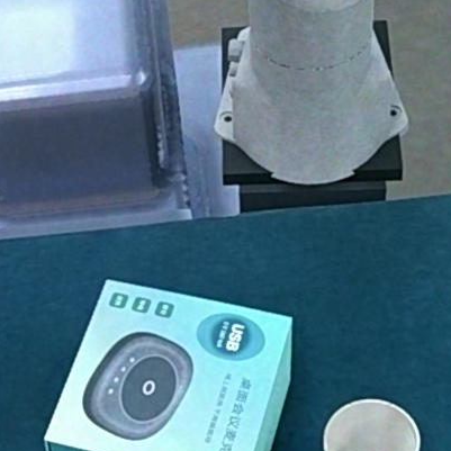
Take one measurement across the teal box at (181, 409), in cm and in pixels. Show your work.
Actual size ≈ 17.7 cm
Edge pixels: (67, 381), (275, 433)
Size in the image = √((275 - 67)² + (433 - 381)²) = 214 px
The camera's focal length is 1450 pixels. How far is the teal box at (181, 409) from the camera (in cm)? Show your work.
Distance = focal length × actual size / size in the image = 1450 × 17.7 / 214 = 119.9 cm
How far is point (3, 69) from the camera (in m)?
1.521
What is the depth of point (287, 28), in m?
1.263
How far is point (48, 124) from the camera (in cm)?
152.2
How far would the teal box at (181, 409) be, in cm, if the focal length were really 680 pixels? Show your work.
Distance = focal length × actual size / size in the image = 680 × 17.7 / 214 = 56.2 cm
